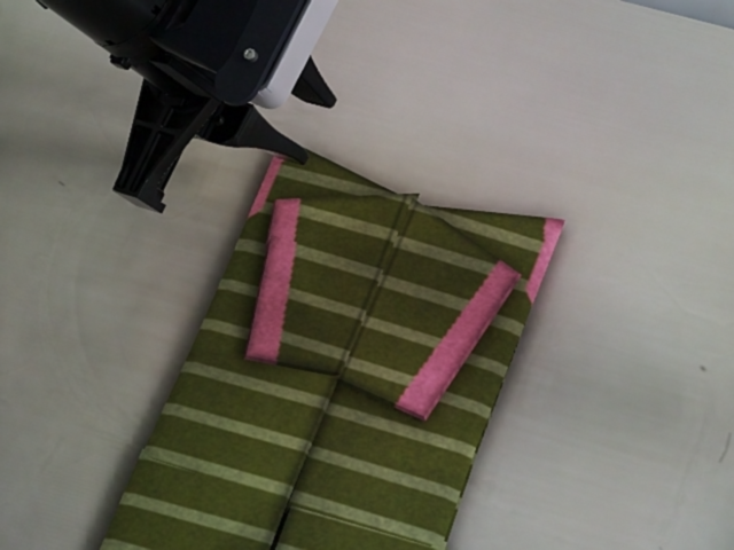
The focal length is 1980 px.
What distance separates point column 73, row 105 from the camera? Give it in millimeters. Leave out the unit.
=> 1113
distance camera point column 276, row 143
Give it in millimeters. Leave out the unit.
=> 1007
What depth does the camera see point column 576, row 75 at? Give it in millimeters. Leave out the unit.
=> 1125
